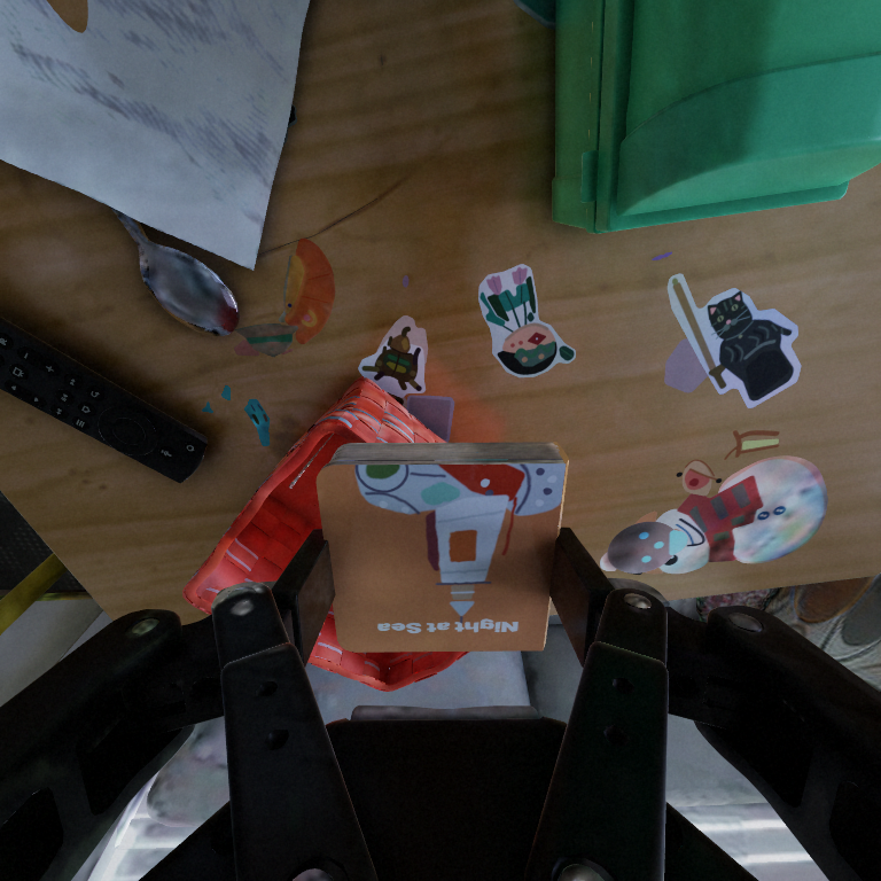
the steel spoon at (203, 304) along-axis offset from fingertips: 3.2 inches
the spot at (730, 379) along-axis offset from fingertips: 4.1 inches
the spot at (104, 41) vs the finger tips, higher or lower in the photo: higher
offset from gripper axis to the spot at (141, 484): 7.8 inches to the left / 0.8 inches down
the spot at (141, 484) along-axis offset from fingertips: 4.9 inches
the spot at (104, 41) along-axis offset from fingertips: 2.6 inches
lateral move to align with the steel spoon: 4.7 inches to the left
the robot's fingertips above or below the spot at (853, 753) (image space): above
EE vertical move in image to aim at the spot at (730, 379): up
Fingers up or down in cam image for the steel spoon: up
